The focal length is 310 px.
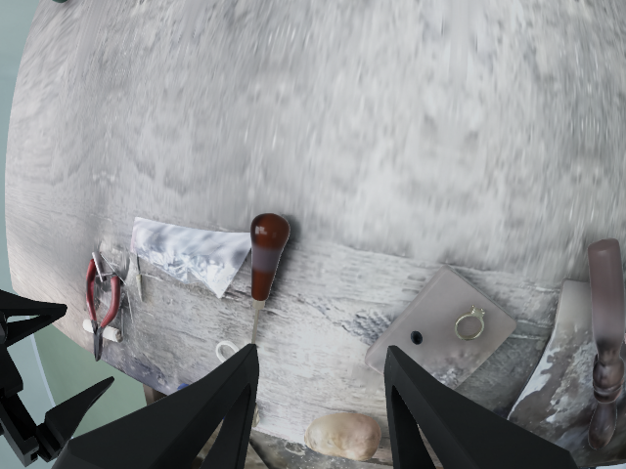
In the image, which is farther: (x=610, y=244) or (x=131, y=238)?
(x=131, y=238)

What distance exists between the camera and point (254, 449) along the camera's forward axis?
0.369 meters

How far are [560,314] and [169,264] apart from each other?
280 millimetres

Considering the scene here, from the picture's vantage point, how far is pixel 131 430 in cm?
4.4

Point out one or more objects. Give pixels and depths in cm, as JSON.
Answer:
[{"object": "red handled pliers", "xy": [116, 297], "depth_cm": 24.5}, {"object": "ring", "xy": [477, 312], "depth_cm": 15.0}, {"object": "dark brown turned cylinder", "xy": [606, 364], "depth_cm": 12.2}, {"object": "crumpled plastic bag", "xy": [228, 251], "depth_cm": 20.7}, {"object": "square block", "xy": [456, 367], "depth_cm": 16.3}]

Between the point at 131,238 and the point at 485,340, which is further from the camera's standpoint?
the point at 131,238

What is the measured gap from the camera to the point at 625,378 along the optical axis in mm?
130

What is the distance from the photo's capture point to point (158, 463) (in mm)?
38

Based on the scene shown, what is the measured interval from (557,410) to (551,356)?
5.4 centimetres

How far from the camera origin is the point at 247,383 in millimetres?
93

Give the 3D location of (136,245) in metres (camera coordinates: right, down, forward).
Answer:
(-0.150, 0.010, 0.235)

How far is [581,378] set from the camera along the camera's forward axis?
14.3 centimetres

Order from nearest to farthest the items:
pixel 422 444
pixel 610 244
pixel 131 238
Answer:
pixel 422 444 → pixel 610 244 → pixel 131 238

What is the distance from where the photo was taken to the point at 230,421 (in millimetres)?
86

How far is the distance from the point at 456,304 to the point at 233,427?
0.433 feet

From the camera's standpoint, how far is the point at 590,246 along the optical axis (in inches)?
5.12

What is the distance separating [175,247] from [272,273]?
0.283ft

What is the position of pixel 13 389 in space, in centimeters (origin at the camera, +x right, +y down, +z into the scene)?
(-17.8, 9.2, 10.5)
